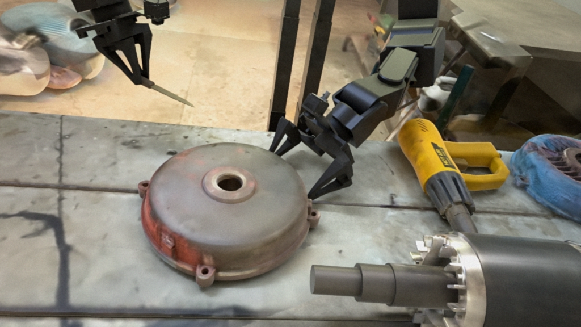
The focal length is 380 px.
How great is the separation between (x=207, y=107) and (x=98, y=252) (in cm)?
192.6

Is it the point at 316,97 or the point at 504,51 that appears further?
the point at 504,51

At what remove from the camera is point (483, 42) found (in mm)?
1290

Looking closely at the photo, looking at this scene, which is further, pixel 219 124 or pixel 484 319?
pixel 219 124

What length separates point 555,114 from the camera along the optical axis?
1842 mm

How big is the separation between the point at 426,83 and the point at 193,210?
1.721 feet

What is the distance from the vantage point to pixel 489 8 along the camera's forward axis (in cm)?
170.5

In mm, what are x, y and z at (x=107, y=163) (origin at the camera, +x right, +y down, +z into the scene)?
(-286, 0, 597)

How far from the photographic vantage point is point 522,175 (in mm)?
711

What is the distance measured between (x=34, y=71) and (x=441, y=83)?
1.974 metres

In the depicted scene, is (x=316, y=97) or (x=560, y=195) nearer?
(x=316, y=97)

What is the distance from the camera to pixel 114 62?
59.5cm

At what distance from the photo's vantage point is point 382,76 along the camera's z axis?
0.627 metres

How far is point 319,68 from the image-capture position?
116.5 centimetres

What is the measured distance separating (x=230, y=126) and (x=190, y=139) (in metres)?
1.543

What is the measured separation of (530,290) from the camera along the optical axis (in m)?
0.378

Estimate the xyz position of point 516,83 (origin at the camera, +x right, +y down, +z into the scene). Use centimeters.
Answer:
(80.3, -28.5, 135.6)
